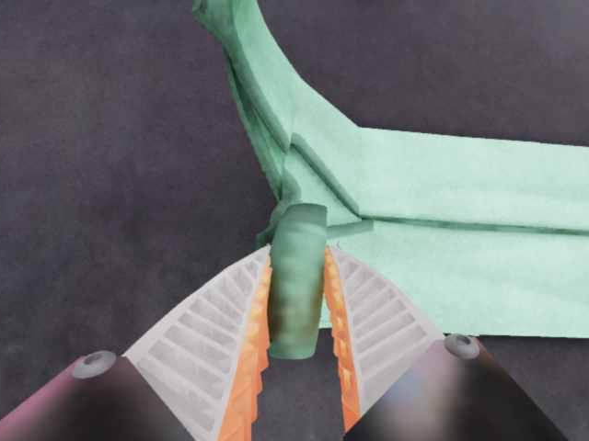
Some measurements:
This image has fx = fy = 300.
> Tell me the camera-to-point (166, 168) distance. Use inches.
9.2 inches
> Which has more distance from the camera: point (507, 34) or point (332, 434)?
point (507, 34)
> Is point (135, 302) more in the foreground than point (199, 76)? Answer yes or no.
yes
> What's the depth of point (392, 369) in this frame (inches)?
1.6 inches
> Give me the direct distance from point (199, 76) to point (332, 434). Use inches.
11.3 inches
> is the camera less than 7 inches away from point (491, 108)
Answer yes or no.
no
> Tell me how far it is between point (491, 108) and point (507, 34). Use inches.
3.4 inches
